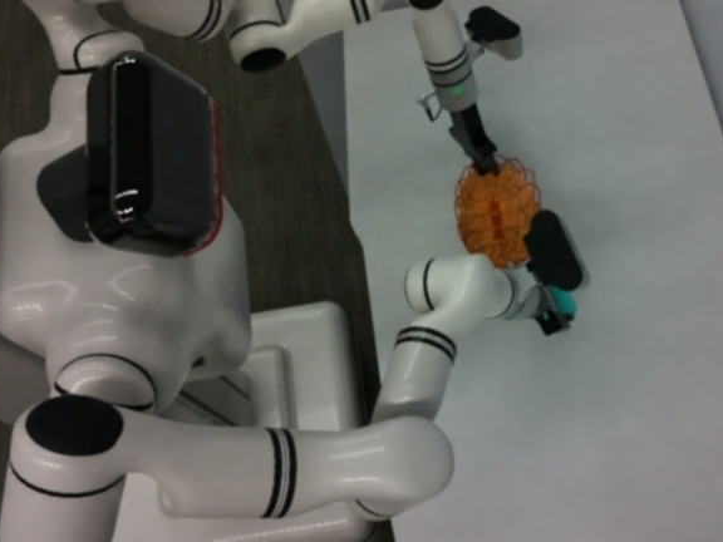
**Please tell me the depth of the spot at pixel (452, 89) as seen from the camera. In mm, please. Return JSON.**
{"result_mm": 1059}

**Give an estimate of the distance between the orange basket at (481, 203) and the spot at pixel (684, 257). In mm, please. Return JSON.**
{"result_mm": 319}

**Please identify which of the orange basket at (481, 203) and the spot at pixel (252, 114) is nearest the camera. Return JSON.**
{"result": "orange basket at (481, 203)"}

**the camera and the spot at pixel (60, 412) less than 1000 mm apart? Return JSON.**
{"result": true}

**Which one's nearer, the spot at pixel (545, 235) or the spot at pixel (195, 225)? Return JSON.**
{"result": "spot at pixel (195, 225)"}

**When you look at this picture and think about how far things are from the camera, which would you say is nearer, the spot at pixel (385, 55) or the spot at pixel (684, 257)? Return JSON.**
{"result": "spot at pixel (684, 257)"}

